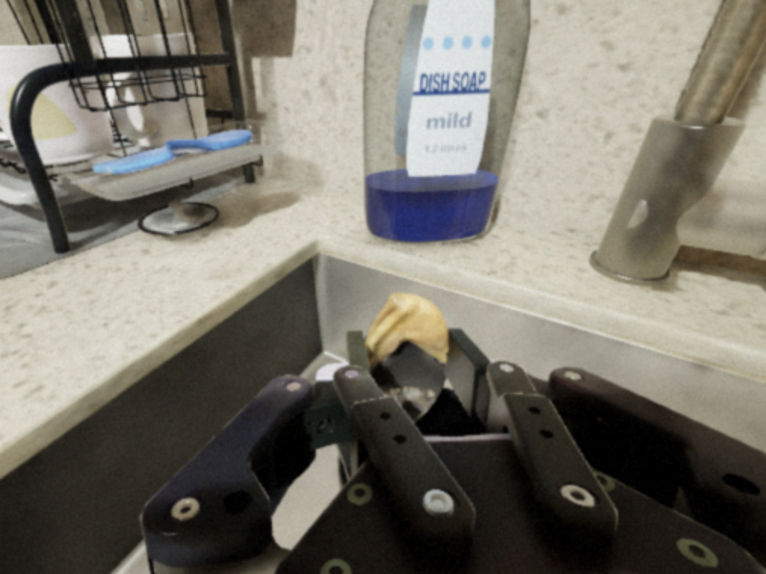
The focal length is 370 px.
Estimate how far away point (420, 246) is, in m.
0.34
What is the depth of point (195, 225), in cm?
37.3
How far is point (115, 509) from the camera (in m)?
0.25
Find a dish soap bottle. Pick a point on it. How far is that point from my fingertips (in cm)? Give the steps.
Where the fingertips would meet: at (403, 350), depth ≈ 16.8 cm
Dish soap bottle: at (457, 43), depth ≈ 25.8 cm
Forward = object depth - fingertip depth = 25.8 - 16.8 = 9.0 cm
Right of the fingertips ≈ 5.3 cm
Down from the fingertips ≈ -19.9 cm
Total distance = sqrt(forward^2 + right^2 + down^2) = sqrt(9.0^2 + 5.3^2 + (-19.9)^2) = 22.5 cm
